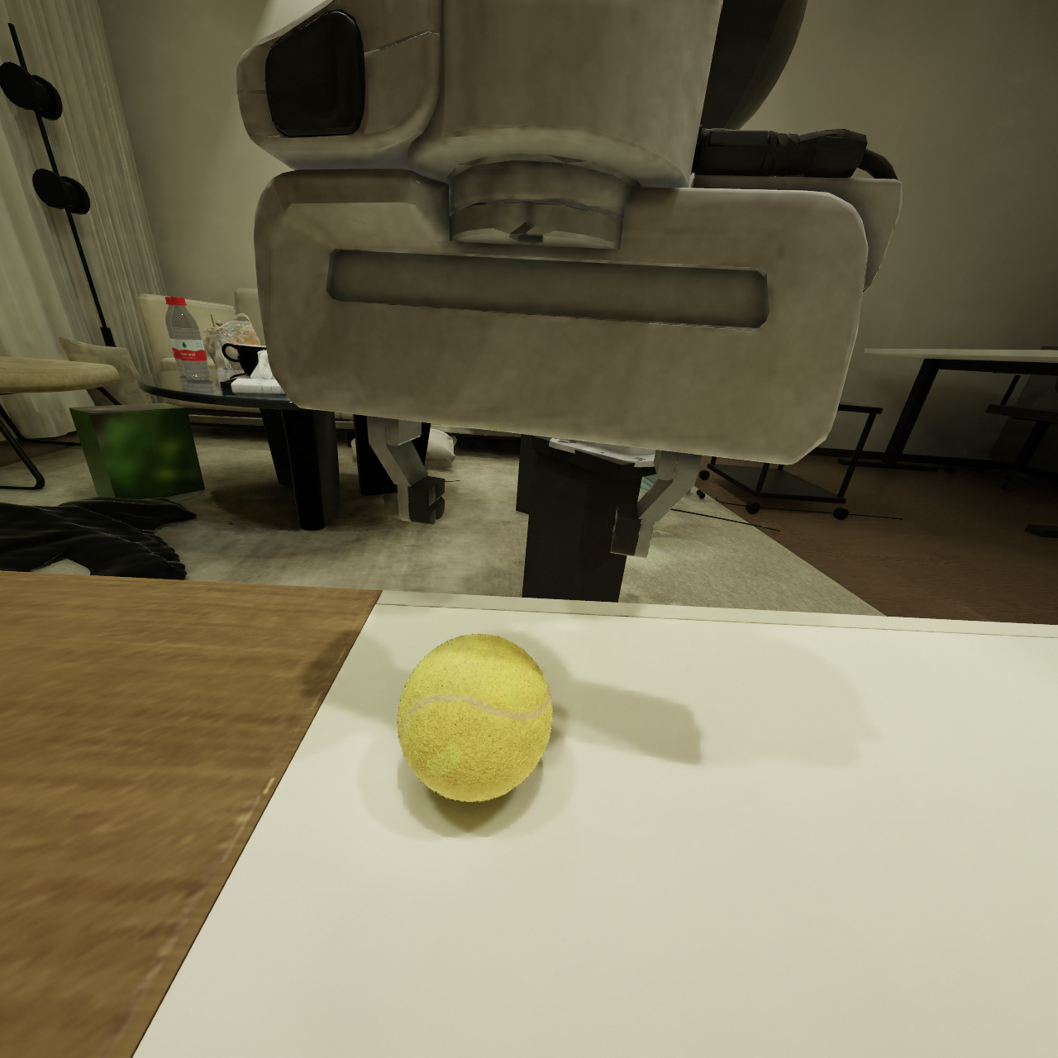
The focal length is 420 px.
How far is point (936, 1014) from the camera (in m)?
0.127
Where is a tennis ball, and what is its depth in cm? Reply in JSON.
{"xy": [451, 714], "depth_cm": 14.9}
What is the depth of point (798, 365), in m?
0.126
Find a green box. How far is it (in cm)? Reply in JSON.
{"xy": [162, 449], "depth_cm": 140.7}
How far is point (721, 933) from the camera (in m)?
0.141
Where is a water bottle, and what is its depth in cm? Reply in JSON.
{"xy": [198, 369], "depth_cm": 119.0}
